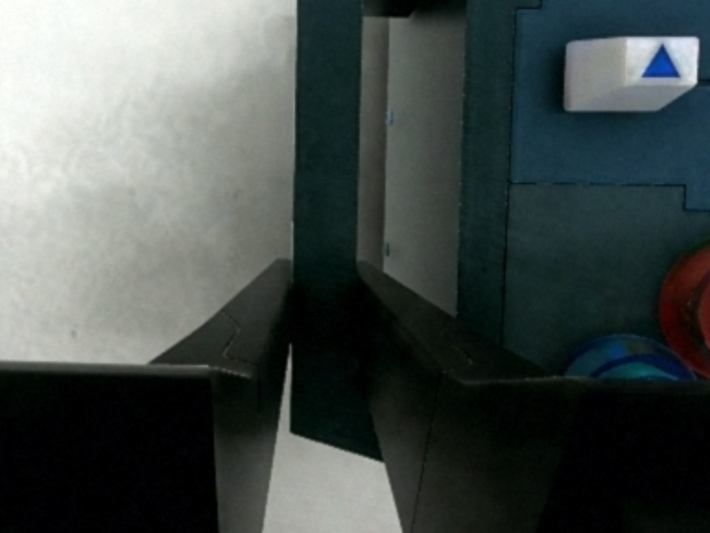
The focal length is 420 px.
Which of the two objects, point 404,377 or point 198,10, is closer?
point 404,377

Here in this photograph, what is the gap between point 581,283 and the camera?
4.16 inches

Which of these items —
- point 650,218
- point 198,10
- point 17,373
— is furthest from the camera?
point 198,10

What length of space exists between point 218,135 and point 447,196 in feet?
0.35

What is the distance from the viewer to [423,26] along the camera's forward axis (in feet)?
0.39

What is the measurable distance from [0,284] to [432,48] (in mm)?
197

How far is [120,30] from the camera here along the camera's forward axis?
0.15 metres

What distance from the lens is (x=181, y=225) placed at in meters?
0.17

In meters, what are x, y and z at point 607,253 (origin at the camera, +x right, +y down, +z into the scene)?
(0.053, -0.004, 0.105)

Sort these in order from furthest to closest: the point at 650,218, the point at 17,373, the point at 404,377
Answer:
the point at 650,218, the point at 404,377, the point at 17,373

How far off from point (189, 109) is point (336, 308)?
0.392ft

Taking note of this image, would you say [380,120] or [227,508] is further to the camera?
[380,120]

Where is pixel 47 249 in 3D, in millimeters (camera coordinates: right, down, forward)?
(-136, -7, 164)

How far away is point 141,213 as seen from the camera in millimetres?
168

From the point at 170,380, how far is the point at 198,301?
157 millimetres

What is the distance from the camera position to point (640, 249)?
10.6 centimetres

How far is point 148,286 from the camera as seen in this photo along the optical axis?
17.5 centimetres

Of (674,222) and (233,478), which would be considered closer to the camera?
(233,478)

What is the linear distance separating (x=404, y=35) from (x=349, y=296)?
94 millimetres

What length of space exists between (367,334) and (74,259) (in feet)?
0.48

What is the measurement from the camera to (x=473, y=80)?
9.3 cm

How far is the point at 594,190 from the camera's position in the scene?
10.2 cm

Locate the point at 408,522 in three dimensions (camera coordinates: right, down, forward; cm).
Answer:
(0.7, 4.1, 7.8)
